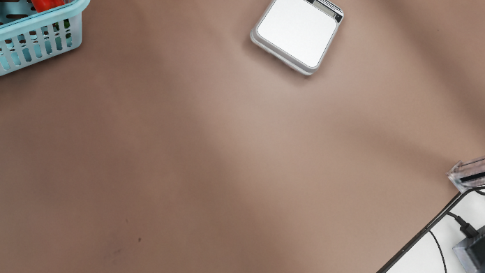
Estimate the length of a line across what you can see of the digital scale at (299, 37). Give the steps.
Physical size ≈ 14.5 cm
Opposite edges: (268, 6), (329, 47)
Size in the image = √((329 − 268)² + (47 − 6)²) = 73 px
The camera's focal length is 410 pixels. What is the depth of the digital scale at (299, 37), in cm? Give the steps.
Distance from the camera = focal length × physical size / size in the image = 410 × 14.5 / 73 = 81.4 cm
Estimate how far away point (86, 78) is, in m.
0.69
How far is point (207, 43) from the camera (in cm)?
78.5
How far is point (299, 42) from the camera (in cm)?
79.4
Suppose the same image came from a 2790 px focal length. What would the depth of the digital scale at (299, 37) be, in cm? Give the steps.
Distance from the camera = focal length × physical size / size in the image = 2790 × 14.5 / 73 = 554.2 cm
